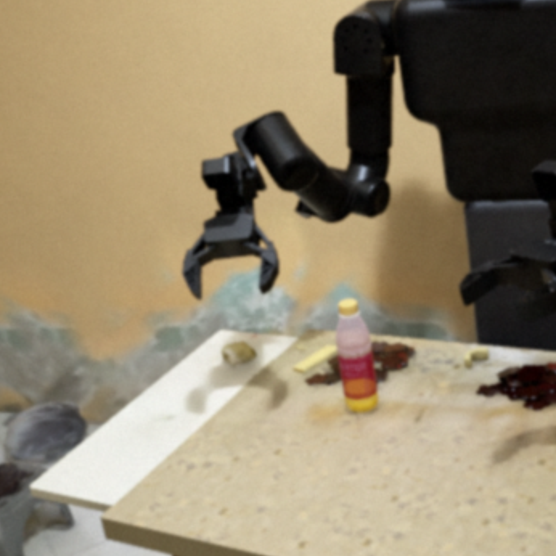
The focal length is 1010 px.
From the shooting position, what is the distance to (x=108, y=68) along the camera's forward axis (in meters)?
2.52

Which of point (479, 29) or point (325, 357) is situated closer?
point (479, 29)

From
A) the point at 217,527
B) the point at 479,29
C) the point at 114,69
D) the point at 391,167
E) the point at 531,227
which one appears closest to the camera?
the point at 217,527

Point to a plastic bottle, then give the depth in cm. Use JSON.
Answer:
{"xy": [355, 331], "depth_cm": 155.2}

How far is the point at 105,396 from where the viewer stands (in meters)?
2.93

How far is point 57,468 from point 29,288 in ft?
4.52

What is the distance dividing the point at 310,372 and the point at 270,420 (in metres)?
0.16

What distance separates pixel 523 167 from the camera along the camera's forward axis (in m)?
1.69

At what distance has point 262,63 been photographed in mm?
2343

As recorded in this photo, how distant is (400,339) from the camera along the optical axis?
1823 mm

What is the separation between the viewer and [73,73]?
256.5 centimetres

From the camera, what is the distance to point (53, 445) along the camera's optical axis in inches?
108.73

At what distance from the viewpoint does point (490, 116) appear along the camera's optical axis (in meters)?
1.65

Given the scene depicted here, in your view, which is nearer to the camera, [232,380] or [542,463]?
[542,463]

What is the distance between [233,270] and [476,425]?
117.4 centimetres

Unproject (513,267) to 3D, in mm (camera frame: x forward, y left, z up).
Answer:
(1299, -304, 14)

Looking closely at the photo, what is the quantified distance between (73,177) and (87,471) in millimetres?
1277

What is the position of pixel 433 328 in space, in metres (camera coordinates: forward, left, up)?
(2.424, -0.373, -0.121)
